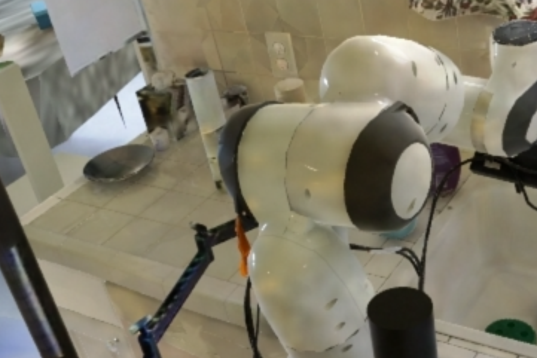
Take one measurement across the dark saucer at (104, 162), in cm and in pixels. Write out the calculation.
Physical size ≈ 17.8 cm
Edges: (83, 175), (154, 151)
Size in pixels = √((154 - 83)² + (175 - 151)²) = 75 px
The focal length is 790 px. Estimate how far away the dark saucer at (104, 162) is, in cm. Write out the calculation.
Distance from the camera = focal length · physical size / size in pixels = 790 · 17.8 / 75 = 187.5 cm
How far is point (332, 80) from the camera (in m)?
0.763
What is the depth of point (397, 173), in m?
0.670
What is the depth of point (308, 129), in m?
0.706
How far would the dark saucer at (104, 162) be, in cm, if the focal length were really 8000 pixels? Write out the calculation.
Distance from the camera = focal length · physical size / size in pixels = 8000 · 17.8 / 75 = 1898.7 cm
